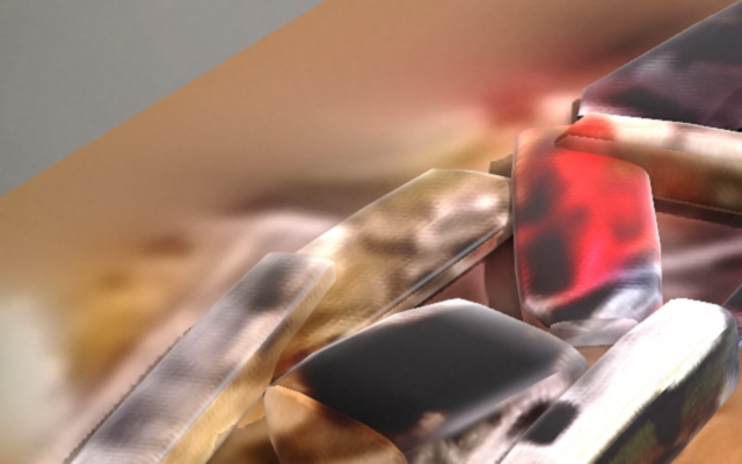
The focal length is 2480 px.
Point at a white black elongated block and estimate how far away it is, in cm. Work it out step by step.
Location: (682, 393)
Edge pixels: (592, 365), (680, 453)
Size in pixels = √((680 − 592)² + (453 − 365)²) = 124 px
True size ≈ 3.6 cm
Distance = focal length × true size ÷ size in pixels = 2480 × 3.6 ÷ 124 = 72.0 cm
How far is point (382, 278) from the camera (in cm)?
79.8
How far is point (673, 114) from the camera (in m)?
0.911
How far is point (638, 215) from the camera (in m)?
0.816
